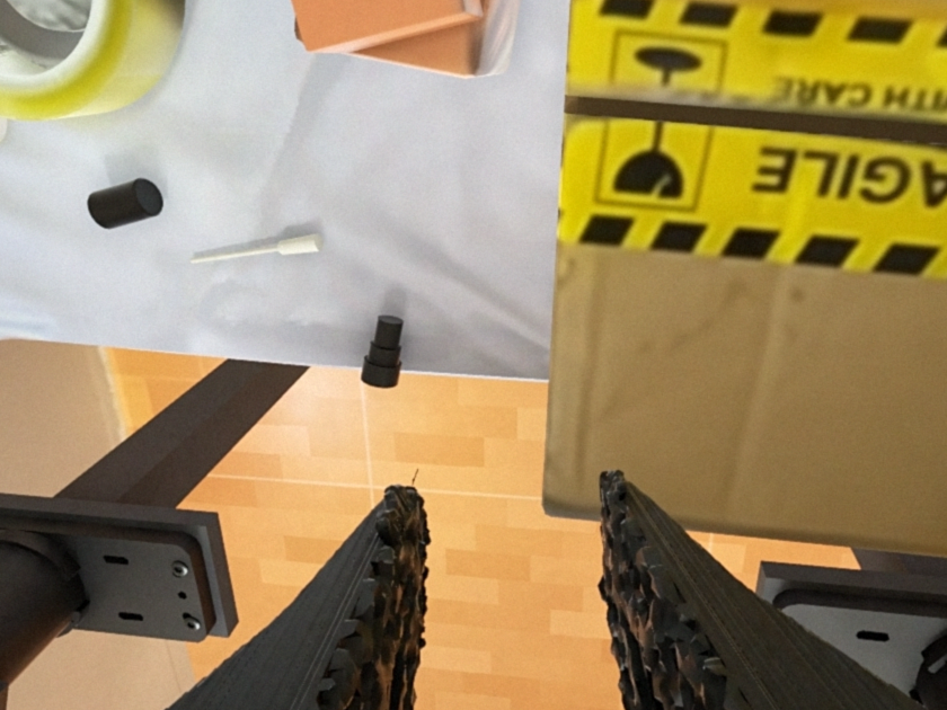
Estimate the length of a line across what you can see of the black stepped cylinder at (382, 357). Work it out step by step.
Physical size: about 3.4 cm
Endpoints: (378, 387), (390, 315)
Apparent size = sqrt((390 - 378)^2 + (387 - 315)^2) = 73 px
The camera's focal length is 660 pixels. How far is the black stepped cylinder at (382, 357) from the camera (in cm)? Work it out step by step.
Depth = focal length * physical size / apparent size = 660 * 3.4 / 73 = 30.7 cm
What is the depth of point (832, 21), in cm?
13.9
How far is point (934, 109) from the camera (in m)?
0.142
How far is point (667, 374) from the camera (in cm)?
17.2
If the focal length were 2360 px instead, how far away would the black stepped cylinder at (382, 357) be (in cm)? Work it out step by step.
Depth = focal length * physical size / apparent size = 2360 * 3.4 / 73 = 109.9 cm
